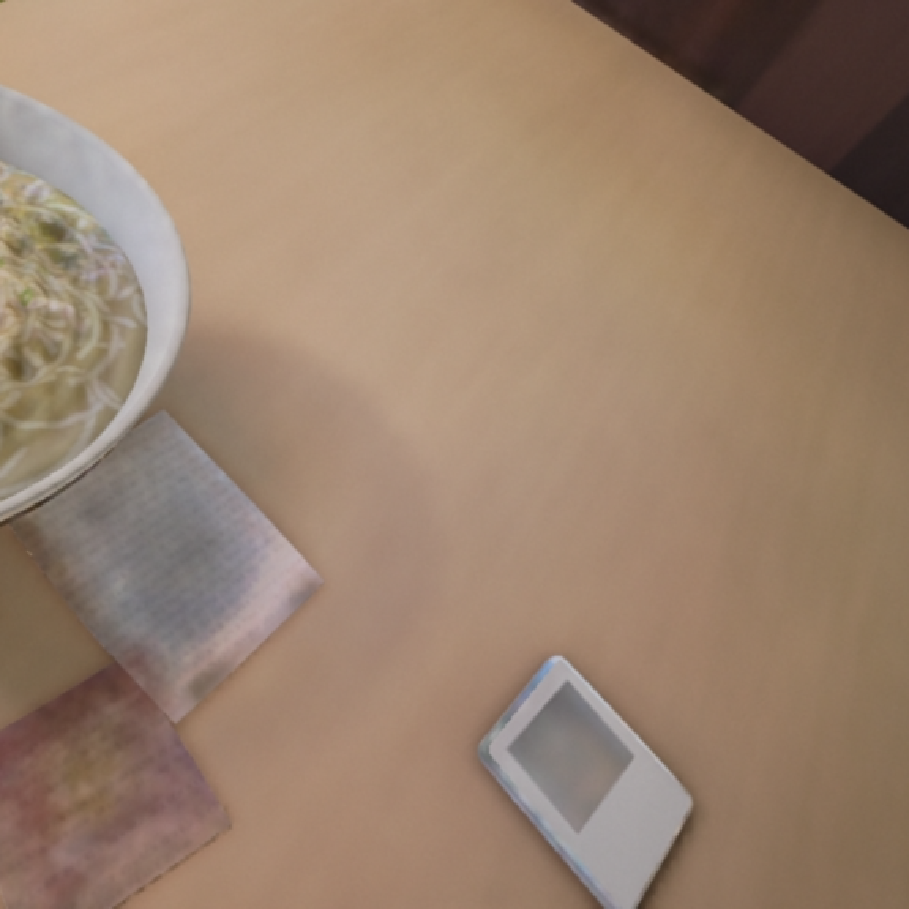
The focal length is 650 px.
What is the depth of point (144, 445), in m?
0.313
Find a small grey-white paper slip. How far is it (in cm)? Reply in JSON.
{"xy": [160, 570], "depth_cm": 28.8}
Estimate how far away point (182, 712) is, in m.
0.264
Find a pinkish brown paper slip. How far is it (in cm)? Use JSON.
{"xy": [117, 764], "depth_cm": 24.9}
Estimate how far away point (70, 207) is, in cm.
27.1
